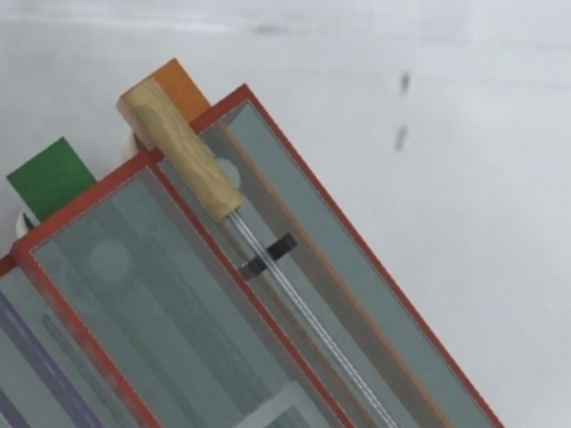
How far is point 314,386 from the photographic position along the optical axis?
94.9 centimetres

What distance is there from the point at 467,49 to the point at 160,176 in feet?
1.082

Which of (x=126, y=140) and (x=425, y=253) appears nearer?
(x=126, y=140)

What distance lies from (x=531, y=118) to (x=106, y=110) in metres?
0.283

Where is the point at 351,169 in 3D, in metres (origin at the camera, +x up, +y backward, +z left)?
(0.029, -1.177, -0.043)

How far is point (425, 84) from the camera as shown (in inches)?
47.05

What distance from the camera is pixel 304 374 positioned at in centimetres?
94.8

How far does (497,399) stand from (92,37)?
0.349 m

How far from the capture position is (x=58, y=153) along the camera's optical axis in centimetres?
98.0

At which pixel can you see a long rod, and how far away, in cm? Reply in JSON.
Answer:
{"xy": [143, 97], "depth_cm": 92.9}

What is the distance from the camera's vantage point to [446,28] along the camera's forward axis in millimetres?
1204

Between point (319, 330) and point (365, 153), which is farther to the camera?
point (365, 153)

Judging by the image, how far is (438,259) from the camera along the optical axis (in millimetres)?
1179

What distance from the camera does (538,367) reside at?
1.182 metres

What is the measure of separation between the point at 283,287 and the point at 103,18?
0.981 ft

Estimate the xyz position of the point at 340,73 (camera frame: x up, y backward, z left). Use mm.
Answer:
(92, -1185, -36)

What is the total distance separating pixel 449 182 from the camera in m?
1.189

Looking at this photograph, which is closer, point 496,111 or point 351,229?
point 351,229
